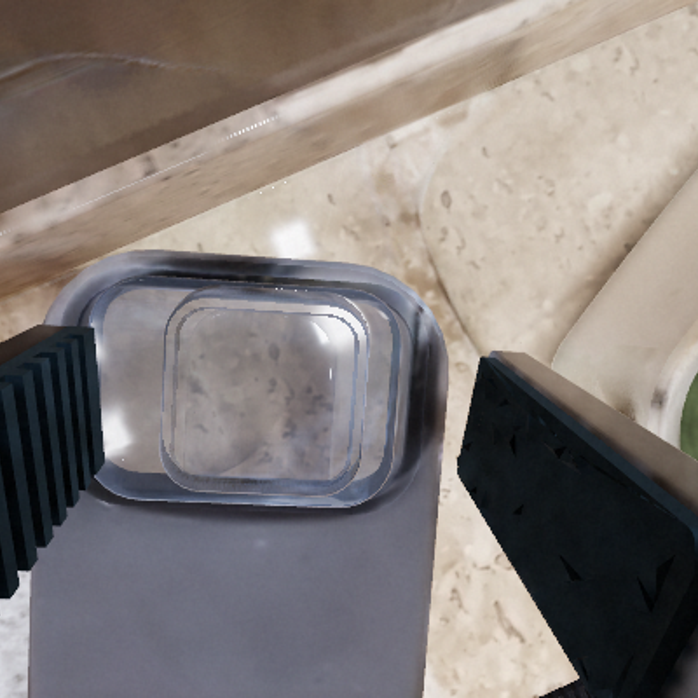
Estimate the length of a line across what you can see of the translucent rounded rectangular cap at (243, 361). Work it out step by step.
Real span ≈ 4.8 cm
Endpoints: (238, 503), (247, 282)
Span in the image = √((247 - 238)² + (503 - 282)²) = 221 px
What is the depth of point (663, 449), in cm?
4.5
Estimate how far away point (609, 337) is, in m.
0.216
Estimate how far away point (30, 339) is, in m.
0.063
